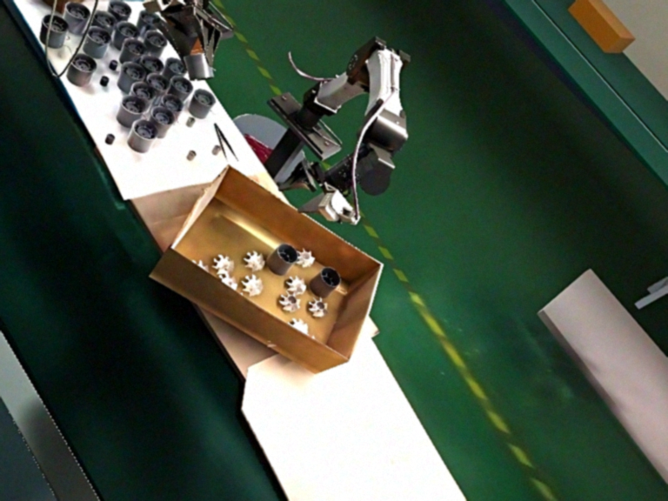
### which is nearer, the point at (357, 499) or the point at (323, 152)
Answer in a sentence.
The point at (357, 499) is nearer the lens.

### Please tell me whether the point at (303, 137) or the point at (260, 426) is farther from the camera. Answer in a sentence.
I'd go with the point at (303, 137).

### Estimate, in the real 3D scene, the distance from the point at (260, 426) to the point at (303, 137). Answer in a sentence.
I'd say 2.7 feet.

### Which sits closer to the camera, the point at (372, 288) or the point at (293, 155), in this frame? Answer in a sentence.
It's the point at (372, 288).

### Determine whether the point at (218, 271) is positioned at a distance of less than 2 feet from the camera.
No.

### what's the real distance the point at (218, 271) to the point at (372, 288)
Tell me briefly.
Approximately 1.1 feet.

